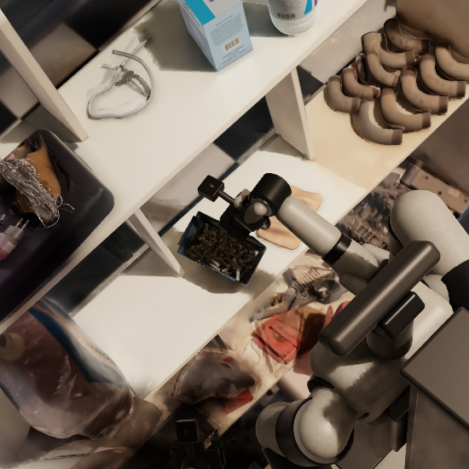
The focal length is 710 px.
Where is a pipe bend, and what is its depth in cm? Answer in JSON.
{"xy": [368, 128], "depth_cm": 164.4}
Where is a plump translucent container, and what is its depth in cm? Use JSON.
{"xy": [77, 385], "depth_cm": 130.3}
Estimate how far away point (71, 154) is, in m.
1.10
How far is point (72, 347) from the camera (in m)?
1.37
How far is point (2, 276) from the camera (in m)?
1.03
